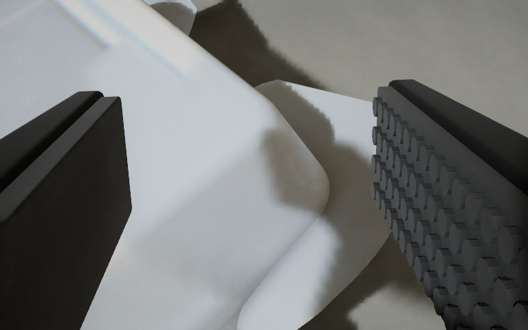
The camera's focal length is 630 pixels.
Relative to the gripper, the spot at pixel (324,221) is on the right.
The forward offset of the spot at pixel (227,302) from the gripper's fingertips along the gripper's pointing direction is 6 cm.
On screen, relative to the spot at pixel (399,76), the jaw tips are lower.
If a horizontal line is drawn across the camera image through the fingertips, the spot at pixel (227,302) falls below it.
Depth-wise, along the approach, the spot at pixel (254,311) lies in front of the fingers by 6 cm.
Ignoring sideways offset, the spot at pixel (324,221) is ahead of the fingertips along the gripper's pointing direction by 8 cm.
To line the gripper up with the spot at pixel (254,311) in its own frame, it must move 6 cm down.
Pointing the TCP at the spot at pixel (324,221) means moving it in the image down.
